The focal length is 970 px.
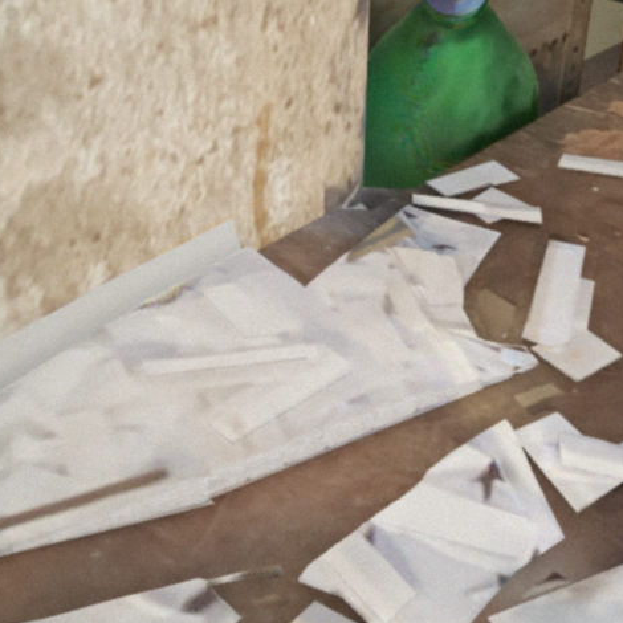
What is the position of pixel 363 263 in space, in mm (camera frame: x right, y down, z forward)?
(20, -18, 363)

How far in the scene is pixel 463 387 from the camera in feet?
1.043

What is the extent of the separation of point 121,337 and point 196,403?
41 mm

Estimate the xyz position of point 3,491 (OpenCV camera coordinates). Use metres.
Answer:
(-0.086, 0.050, 0.276)

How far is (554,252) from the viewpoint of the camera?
0.388 metres

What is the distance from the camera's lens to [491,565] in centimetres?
26.3

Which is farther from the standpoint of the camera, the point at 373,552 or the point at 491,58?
the point at 491,58

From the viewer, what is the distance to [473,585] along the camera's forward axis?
257 millimetres

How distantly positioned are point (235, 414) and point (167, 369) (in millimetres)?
29

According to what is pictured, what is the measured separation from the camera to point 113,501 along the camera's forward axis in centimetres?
27.0

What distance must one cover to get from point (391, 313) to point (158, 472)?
4.10 inches

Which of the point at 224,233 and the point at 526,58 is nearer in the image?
the point at 224,233

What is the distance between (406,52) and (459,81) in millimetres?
29

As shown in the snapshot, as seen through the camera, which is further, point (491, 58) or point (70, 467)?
point (491, 58)

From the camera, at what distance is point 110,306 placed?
0.338m

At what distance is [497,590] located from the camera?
25.6cm

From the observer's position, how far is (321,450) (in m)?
0.298

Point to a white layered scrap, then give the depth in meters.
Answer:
(199,394), 0.297 meters
